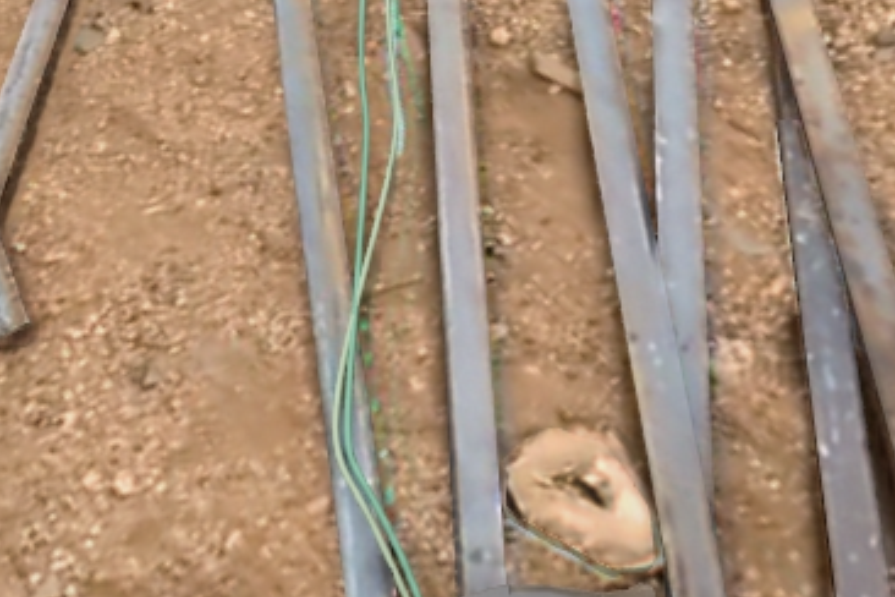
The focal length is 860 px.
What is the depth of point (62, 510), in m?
0.343
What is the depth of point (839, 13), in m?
0.407
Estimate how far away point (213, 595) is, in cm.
32.8
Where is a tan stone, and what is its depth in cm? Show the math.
Location: (558, 500)
Edge pixels: (508, 455), (652, 535)
Apparent span = √((652 - 508)² + (535 - 455)²) = 165 px
Real span ≈ 6.0 cm
Depth = focal length × real span / apparent span = 860 × 6.0 / 165 = 31.3 cm
